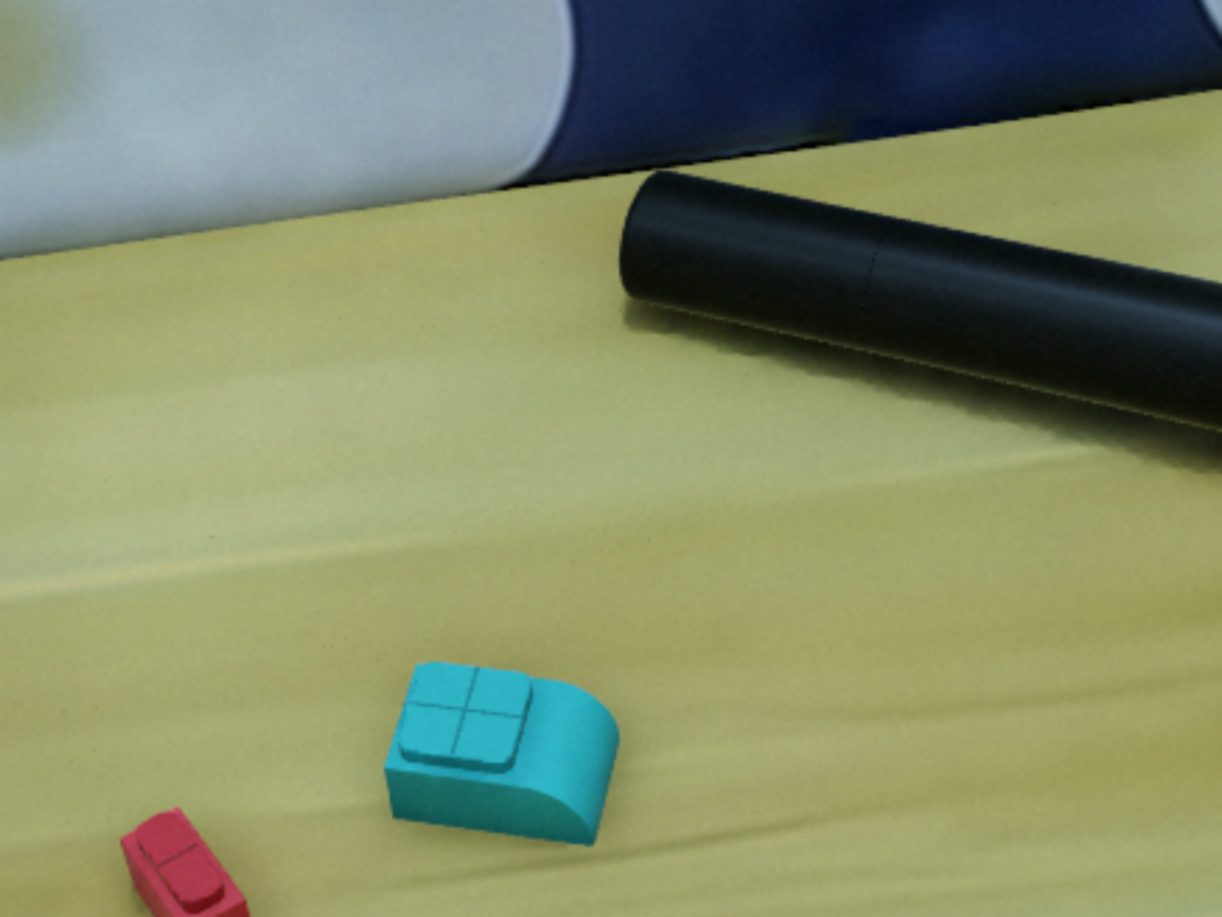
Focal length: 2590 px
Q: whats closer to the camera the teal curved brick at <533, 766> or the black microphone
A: the teal curved brick
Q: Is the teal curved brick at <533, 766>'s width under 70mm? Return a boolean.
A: true
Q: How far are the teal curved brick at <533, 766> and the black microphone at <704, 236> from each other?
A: about 167mm
